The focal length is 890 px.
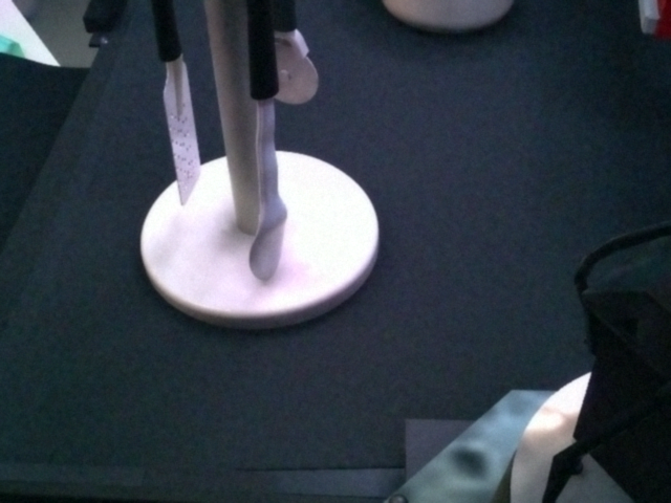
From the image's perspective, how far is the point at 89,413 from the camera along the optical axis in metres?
0.43

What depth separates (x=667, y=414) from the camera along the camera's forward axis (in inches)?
9.94

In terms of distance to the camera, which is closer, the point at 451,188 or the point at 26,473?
the point at 26,473

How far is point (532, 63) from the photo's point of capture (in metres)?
0.65

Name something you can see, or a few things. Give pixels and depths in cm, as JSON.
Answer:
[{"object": "toy serving spoon", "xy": [266, 85], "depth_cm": 39.7}, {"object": "black-handled perforated utensil", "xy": [166, 25], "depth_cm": 41.8}]

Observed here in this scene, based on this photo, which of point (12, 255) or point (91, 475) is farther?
point (12, 255)

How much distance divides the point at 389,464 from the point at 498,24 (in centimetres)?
40.0

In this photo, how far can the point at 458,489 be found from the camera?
0.37 metres

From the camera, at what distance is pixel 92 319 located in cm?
47.8

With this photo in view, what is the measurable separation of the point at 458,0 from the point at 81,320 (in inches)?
14.07

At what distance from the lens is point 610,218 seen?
0.53 meters

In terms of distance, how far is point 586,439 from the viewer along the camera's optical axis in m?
0.25

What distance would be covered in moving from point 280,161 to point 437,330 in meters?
0.15

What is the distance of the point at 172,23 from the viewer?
1.378 ft

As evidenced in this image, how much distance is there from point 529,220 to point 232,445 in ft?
0.74

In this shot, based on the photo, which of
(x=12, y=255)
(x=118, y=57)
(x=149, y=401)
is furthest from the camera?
(x=118, y=57)

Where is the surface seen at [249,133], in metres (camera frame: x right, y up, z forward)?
(-0.044, 0.060, 0.451)

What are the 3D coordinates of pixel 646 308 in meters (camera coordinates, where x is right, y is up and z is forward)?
(0.077, -0.014, 0.220)
